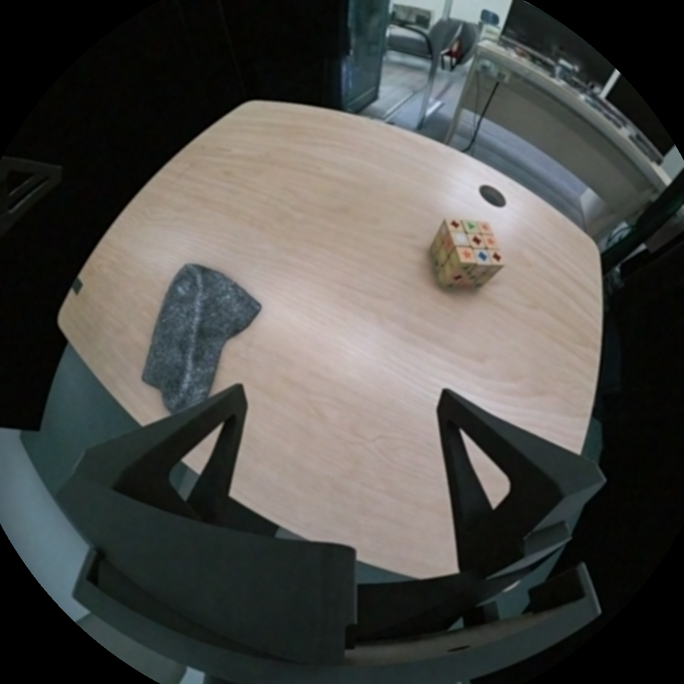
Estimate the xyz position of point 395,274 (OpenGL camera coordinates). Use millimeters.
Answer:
(59, 75, -285)

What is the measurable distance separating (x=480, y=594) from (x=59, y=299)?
1.699 meters

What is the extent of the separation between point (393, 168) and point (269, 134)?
23.1cm

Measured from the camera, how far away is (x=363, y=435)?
241mm

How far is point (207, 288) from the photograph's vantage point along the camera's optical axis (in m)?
0.257

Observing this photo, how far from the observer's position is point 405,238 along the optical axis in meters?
0.298

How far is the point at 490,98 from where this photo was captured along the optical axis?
2.691 feet

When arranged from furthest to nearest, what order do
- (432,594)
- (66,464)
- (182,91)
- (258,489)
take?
(66,464)
(182,91)
(258,489)
(432,594)

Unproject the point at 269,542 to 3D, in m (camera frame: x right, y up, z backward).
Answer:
(-0.012, -0.033, -0.034)

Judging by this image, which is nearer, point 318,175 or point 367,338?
point 367,338

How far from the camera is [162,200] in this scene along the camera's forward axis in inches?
12.54

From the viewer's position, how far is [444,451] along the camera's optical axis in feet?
0.337

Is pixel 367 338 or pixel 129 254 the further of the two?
pixel 129 254

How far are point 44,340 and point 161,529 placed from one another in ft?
5.573

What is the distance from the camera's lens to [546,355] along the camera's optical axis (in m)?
0.264

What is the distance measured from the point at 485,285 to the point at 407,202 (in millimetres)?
148

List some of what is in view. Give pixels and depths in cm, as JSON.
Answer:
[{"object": "wooden puzzle cube", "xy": [473, 242], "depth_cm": 23.3}, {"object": "grey cloth", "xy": [184, 339], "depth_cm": 23.8}]

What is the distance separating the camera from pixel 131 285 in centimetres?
27.9
